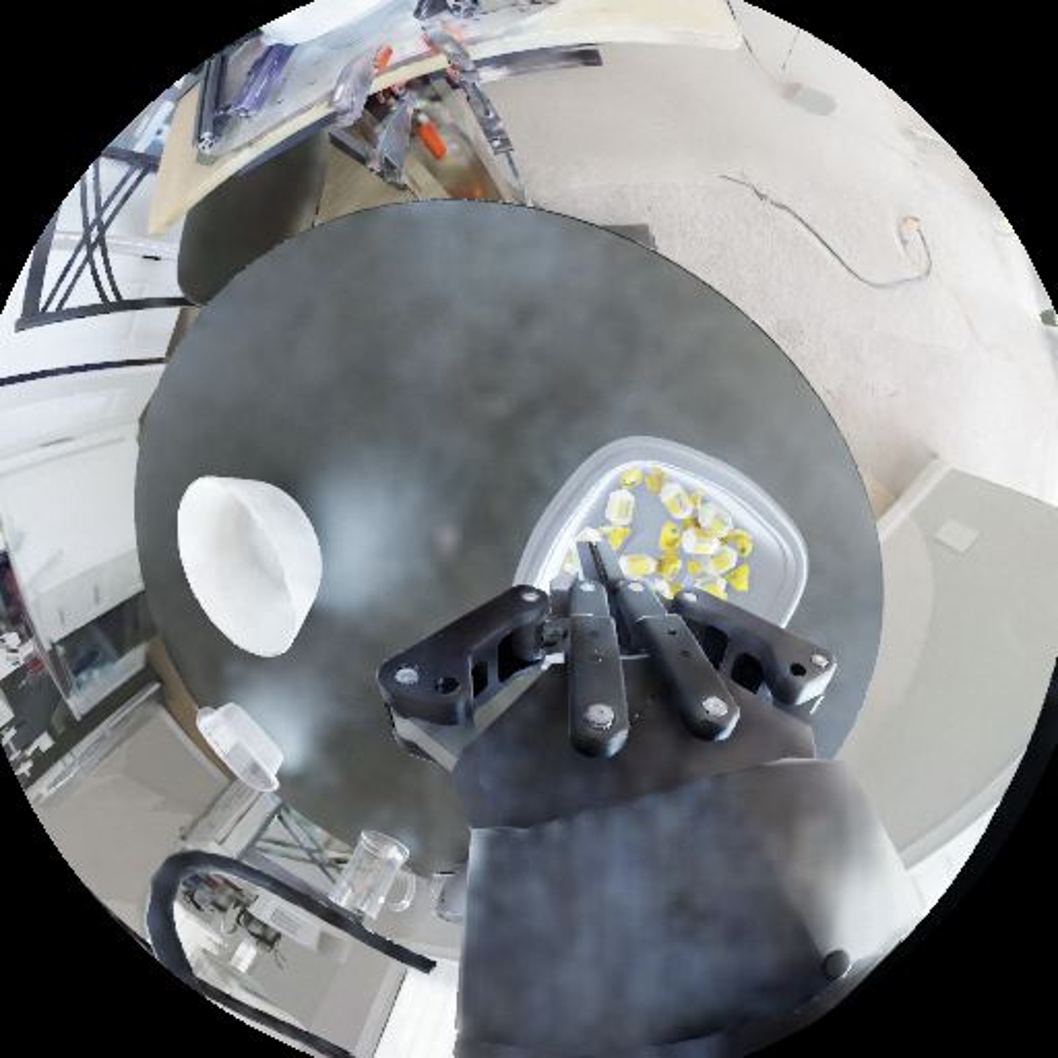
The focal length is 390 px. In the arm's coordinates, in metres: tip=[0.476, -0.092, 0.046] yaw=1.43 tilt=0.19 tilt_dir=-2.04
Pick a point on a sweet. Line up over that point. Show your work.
Sweet: at (616, 538)
Spot straight below the gripper: (593, 501)
Gap right in the picture ≈ 0.017 m
Gap up in the picture ≈ -0.023 m
Picture right, in the arm's axes = (cos(yaw), sin(yaw)) = (cos(1.43), sin(1.43)) = (0.140, 0.990)
Picture up, in the arm's axes = (-sin(yaw), cos(yaw)) = (-0.990, 0.140)
Move = gap right × picture right + gap up × picture up = 0.017 × (0.140, 0.990) + (-0.023) × (-0.990, 0.140) = (0.025, 0.014) m
Goal = tip + move = (0.476, -0.092) + (0.025, 0.014) = (0.501, -0.078) m
Length of the move = √(0.025² + 0.014²) = 0.029 m
Already lined up (within 0.02 m)? 0.029 ≥ 0.02, so no
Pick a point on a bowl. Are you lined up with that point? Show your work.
Bowl: at (230, 567)
Spot straight below the gripper: (593, 501)
Gap right in the picture ≈ -0.343 m
Gap up in the picture ≈ -0.082 m
Picture right, in the arm's axes = (cos(yaw), sin(yaw)) = (cos(1.43), sin(1.43)) = (0.140, 0.990)
Picture up, in the arm's axes = (-sin(yaw), cos(yaw)) = (-0.990, 0.140)
Move = gap right × picture right + gap up × picture up = -0.343 × (0.140, 0.990) + (-0.082) × (-0.990, 0.140) = (0.033, -0.351) m
Goal = tip + move = (0.476, -0.092) + (0.033, -0.351) = (0.509, -0.443) m
Length of the move = √(0.033² + (-0.351)²) = 0.353 m
Lined up (within 0.02 m)? 0.353 ≥ 0.02, so no
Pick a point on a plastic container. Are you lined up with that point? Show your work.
Plastic container: at (778, 569)
Spot straight below the gripper: (593, 501)
Gap right in the picture ≈ 0.128 m
Gap up in the picture ≈ -0.024 m
Picture right, in the arm's axes = (cos(yaw), sin(yaw)) = (cos(1.43), sin(1.43)) = (0.140, 0.990)
Picture up, in the arm's axes = (-sin(yaw), cos(yaw)) = (-0.990, 0.140)
Move = gap right × picture right + gap up × picture up = 0.128 × (0.140, 0.990) + (-0.024) × (-0.990, 0.140) = (0.042, 0.123) m
Goal = tip + move = (0.476, -0.092) + (0.042, 0.123) = (0.518, 0.031) m
Length of the move = √(0.042² + 0.123²) = 0.130 m
Lined up (within 0.02 m)? 0.130 ≥ 0.02, so no
